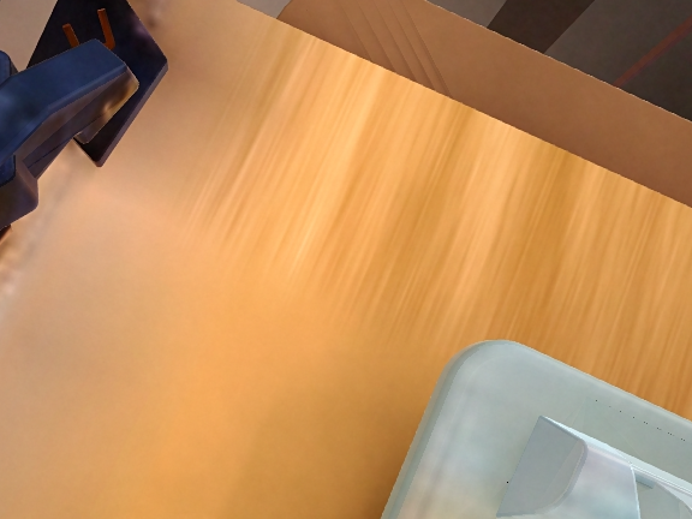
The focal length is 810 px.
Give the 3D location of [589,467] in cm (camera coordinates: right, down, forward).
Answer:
(6.2, 5.4, 21.3)

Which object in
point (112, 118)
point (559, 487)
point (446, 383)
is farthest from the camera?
point (112, 118)

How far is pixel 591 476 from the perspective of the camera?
8.36 inches

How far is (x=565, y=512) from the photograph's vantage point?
0.213m

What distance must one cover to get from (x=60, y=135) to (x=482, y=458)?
166 mm

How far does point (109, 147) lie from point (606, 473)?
0.678 ft

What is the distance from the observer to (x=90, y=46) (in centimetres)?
26.9

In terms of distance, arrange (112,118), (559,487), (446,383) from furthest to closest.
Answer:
(112,118), (446,383), (559,487)

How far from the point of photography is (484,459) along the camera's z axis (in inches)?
9.02

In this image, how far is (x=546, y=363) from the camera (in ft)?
0.778

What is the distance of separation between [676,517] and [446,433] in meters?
0.062

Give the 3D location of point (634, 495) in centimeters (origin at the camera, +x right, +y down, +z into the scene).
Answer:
(7.4, 6.1, 21.3)

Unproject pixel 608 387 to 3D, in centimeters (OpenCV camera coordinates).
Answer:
(7.6, 3.7, 24.0)

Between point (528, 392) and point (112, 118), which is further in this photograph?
point (112, 118)

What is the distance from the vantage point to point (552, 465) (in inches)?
8.66

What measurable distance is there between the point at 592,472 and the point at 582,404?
2.7 centimetres

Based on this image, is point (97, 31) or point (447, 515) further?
point (97, 31)

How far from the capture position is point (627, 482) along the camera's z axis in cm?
21.4

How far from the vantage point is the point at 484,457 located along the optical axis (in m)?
0.229

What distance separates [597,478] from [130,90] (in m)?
0.200

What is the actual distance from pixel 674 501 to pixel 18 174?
20.7 centimetres

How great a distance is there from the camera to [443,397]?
0.233 meters

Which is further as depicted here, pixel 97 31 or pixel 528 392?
pixel 97 31
